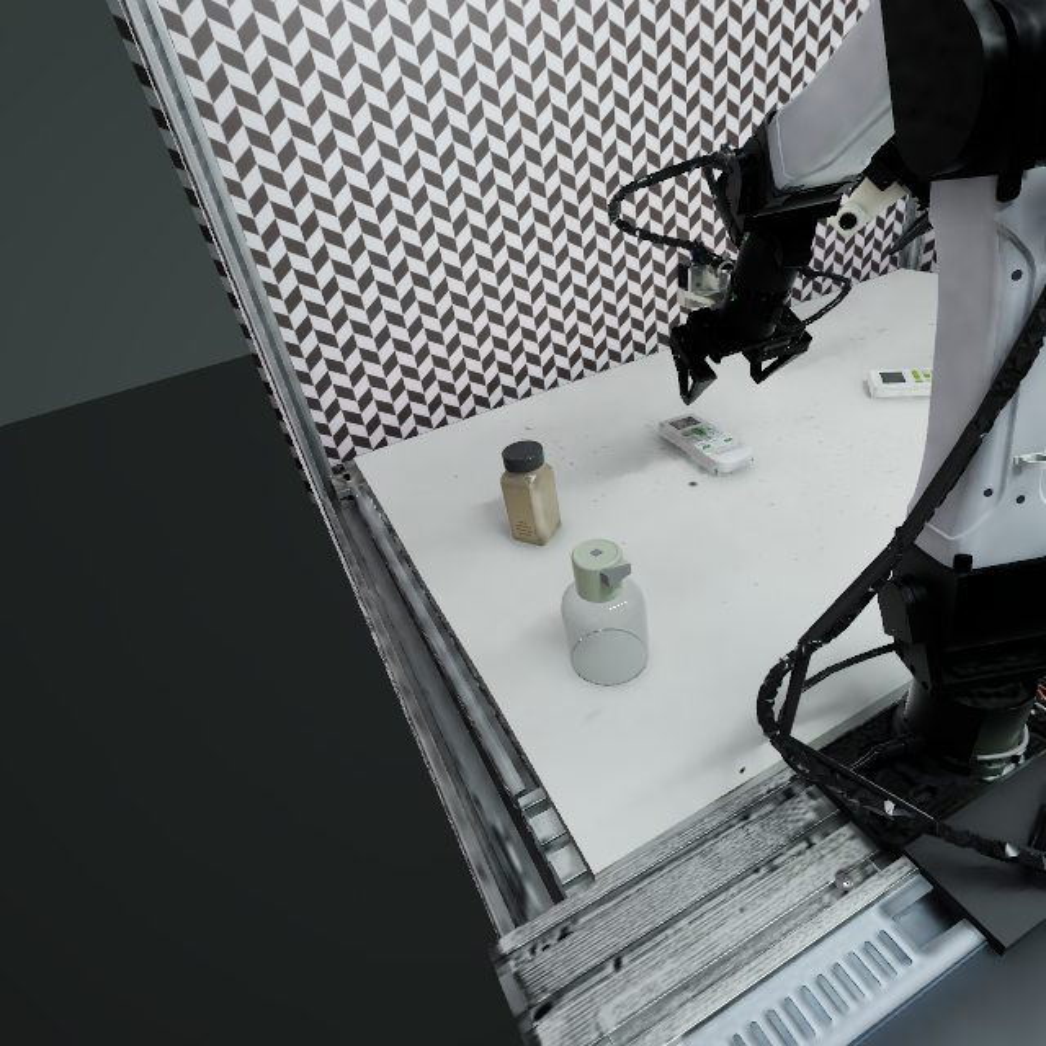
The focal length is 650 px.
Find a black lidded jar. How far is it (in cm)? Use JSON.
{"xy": [535, 515], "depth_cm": 66.9}
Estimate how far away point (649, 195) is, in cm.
101.4
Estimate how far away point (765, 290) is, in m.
0.581
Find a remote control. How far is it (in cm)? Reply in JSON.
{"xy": [916, 381], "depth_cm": 82.5}
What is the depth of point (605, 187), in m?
0.977
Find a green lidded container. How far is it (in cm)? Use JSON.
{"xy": [608, 644], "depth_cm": 49.3}
